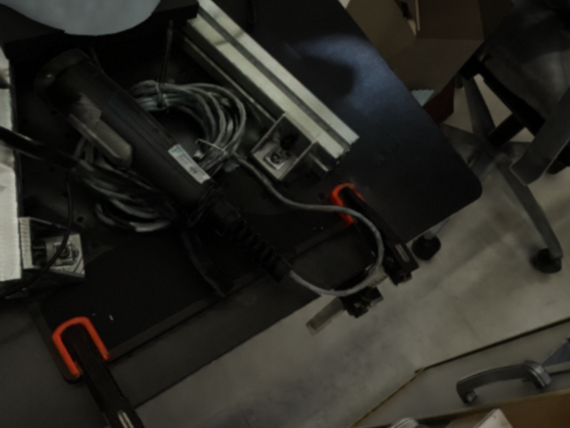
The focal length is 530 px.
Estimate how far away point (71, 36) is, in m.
0.44
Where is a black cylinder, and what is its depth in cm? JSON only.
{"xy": [117, 138], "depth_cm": 41.4}
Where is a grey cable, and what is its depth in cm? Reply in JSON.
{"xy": [200, 91], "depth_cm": 48.2}
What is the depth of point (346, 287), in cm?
55.3
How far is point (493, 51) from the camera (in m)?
1.06
